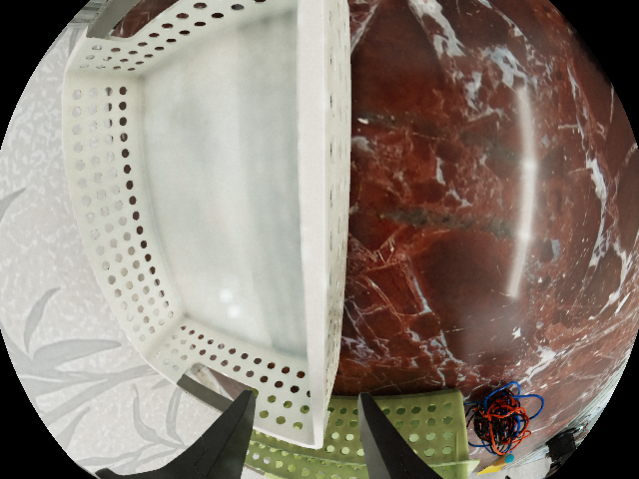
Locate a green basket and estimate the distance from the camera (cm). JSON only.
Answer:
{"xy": [390, 405], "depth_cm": 17.4}

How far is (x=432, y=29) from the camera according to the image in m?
0.073

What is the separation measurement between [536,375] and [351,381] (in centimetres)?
20.9

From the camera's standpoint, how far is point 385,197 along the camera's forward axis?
12.1cm

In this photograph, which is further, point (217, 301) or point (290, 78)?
point (217, 301)

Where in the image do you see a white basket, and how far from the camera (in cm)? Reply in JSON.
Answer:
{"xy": [218, 205], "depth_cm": 15.4}

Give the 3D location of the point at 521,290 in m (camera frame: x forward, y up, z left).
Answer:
(0.112, -0.036, -0.141)

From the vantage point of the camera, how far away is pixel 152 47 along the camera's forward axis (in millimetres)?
88

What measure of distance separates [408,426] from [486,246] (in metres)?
0.166

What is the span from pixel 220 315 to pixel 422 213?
20.7cm

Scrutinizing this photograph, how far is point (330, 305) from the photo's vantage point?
95mm

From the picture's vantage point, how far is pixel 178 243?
18.8 centimetres

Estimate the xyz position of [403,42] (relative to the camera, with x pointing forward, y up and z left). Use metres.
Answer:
(0.082, 0.103, -0.044)

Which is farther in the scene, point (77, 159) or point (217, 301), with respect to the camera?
point (217, 301)

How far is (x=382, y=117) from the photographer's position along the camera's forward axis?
104 mm

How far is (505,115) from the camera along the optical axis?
80 millimetres

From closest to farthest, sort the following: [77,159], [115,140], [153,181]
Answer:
[77,159] → [115,140] → [153,181]

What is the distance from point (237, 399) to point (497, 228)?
16.2cm

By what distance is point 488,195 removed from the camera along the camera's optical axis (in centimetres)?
10.1
